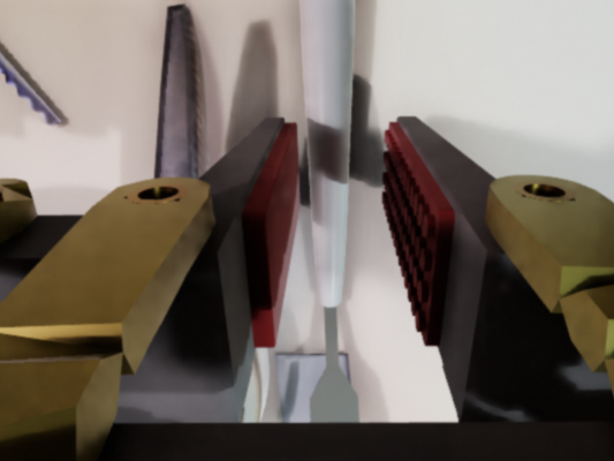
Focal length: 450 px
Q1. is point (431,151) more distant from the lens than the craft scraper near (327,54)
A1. No

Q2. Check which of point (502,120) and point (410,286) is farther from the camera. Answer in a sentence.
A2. In terms of distance to the camera, between point (502,120) and point (410,286) the larger belongs to point (502,120).

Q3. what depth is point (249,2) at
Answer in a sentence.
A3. Seen from the camera, point (249,2) lies at a depth of 120 millimetres.

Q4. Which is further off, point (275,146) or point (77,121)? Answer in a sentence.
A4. Between point (275,146) and point (77,121), the one lying at greater depth is point (77,121).

